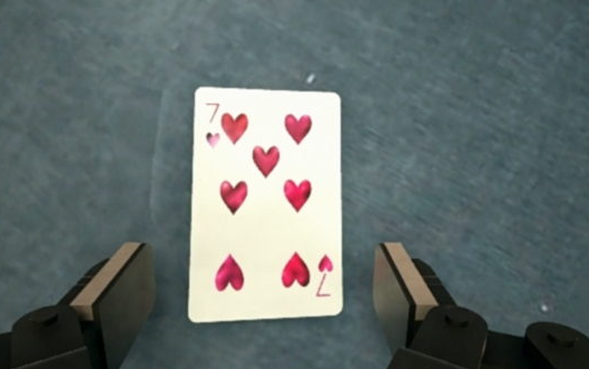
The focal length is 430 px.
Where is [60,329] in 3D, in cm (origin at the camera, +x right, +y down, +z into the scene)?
(-4.7, 2.9, 8.6)

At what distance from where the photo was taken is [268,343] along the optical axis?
15.1cm

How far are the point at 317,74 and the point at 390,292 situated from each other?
0.319 feet

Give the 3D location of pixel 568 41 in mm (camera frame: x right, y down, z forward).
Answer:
(115, -60, 181)

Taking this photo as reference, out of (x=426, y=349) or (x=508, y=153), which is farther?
(x=508, y=153)

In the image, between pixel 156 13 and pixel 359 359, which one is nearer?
pixel 359 359

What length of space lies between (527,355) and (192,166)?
125 mm

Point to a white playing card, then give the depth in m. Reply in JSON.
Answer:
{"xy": [263, 177], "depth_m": 0.163}

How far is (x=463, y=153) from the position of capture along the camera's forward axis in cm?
16.9

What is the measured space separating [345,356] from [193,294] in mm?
58

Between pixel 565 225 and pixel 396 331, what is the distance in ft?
0.316

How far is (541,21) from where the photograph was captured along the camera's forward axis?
0.600ft

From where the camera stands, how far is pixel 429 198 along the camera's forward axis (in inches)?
6.46

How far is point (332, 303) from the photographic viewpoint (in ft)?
0.496

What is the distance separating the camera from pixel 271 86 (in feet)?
0.571

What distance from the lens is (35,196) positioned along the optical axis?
0.531 feet

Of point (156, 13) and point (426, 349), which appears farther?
point (156, 13)

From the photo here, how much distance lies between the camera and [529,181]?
166 millimetres
